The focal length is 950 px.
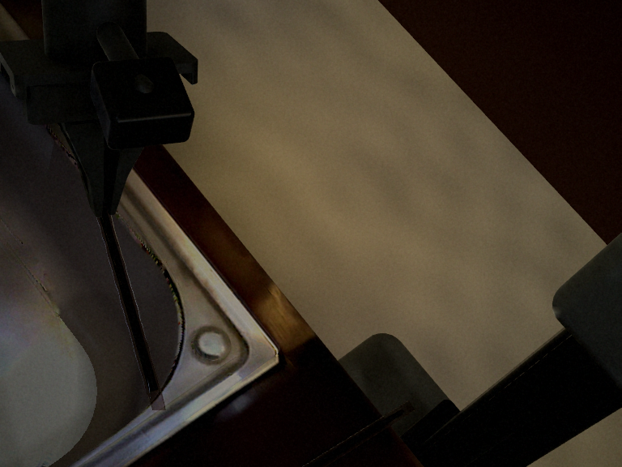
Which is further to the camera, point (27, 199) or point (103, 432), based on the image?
point (27, 199)

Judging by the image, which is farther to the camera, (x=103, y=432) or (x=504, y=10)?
(x=504, y=10)

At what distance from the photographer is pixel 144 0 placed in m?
0.52

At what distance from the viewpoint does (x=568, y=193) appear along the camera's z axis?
6.895 ft

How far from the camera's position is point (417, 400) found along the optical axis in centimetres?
151.8

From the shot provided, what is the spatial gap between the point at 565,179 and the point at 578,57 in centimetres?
29.2

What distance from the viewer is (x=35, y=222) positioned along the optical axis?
98.8 cm

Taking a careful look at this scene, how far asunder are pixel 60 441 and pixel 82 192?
0.24m

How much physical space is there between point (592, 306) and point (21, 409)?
0.54m

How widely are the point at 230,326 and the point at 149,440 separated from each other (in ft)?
0.42

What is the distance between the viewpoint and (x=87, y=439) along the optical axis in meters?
0.91

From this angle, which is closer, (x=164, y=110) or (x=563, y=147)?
(x=164, y=110)

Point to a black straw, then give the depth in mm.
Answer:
(137, 325), 550 mm

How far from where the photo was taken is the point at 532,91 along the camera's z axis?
204.6 cm

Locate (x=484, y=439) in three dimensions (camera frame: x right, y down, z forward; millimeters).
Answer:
(225, 266, 1228)

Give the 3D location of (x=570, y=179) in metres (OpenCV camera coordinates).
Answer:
(0.570, -0.118, 2.080)

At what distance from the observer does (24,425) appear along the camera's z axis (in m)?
0.90

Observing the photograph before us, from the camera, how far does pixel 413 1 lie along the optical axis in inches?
85.92
